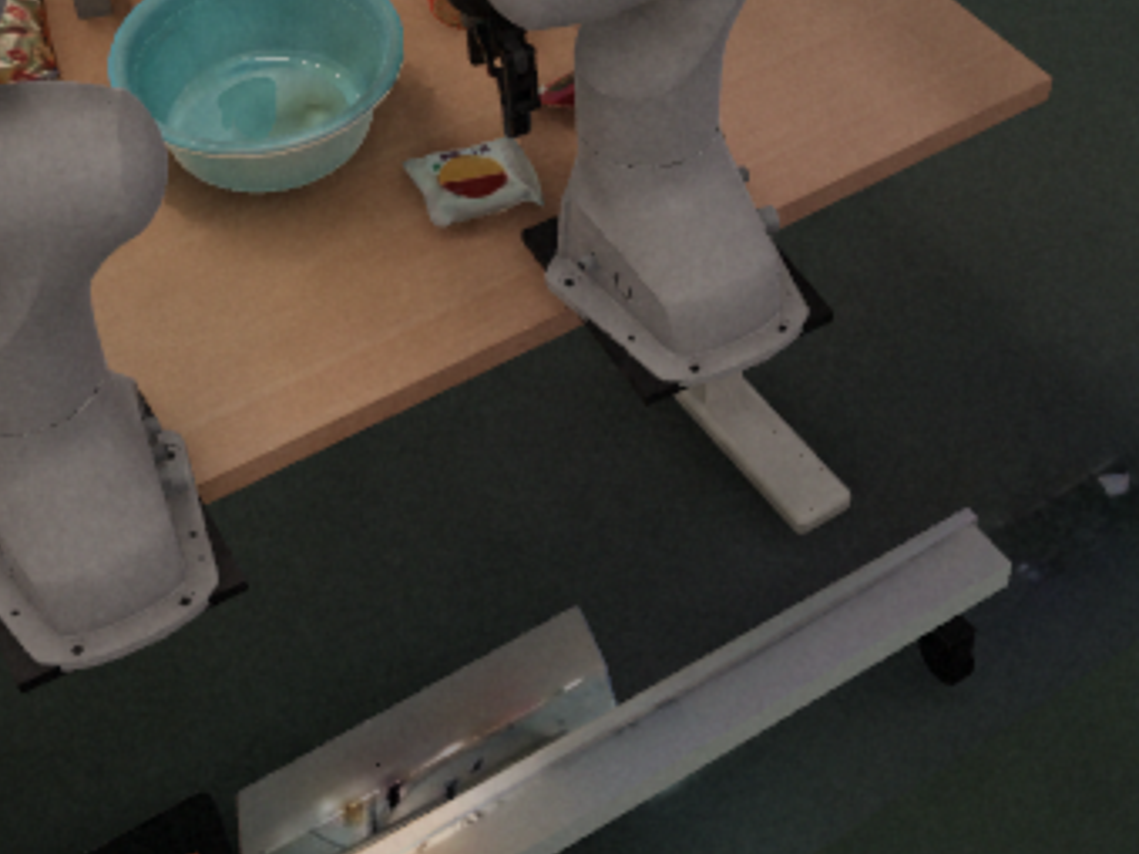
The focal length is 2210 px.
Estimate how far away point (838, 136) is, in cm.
189.6
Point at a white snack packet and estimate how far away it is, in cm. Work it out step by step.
Pixel: (468, 196)
Edge pixels: (424, 194), (534, 167)
Span in the image = sqrt((534 - 424)**2 + (194 - 167)**2) = 113 px
Real span ~ 9.5 cm
Distance = focal length * real span / span in the image = 2210 * 9.5 / 113 = 185.8 cm
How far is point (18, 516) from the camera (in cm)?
151.4
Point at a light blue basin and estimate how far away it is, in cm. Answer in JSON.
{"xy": [236, 31], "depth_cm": 194.2}
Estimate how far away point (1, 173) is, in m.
1.337
